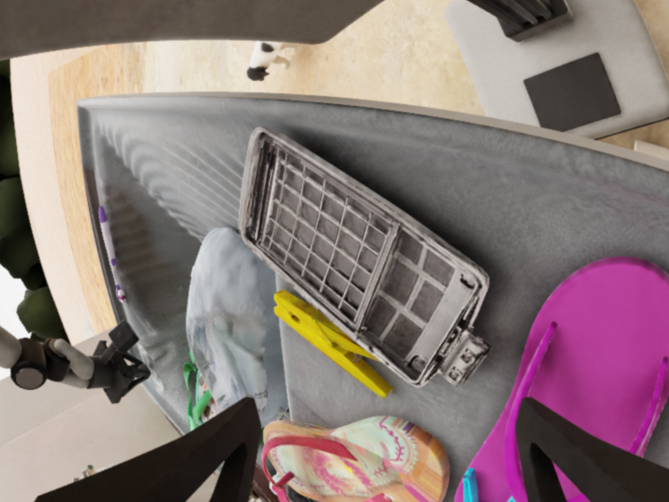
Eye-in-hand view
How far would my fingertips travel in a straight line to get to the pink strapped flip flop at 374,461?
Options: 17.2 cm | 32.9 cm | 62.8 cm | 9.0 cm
17.2 cm

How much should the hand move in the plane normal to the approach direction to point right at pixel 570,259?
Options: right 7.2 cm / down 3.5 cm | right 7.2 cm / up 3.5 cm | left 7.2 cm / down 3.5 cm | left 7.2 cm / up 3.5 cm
right 7.2 cm / up 3.5 cm

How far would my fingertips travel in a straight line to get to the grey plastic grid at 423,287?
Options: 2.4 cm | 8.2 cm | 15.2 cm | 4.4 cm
8.2 cm

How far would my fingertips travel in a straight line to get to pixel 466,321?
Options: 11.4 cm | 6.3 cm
6.3 cm

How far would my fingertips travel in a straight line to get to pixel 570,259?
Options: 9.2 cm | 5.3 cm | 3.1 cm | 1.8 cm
9.2 cm

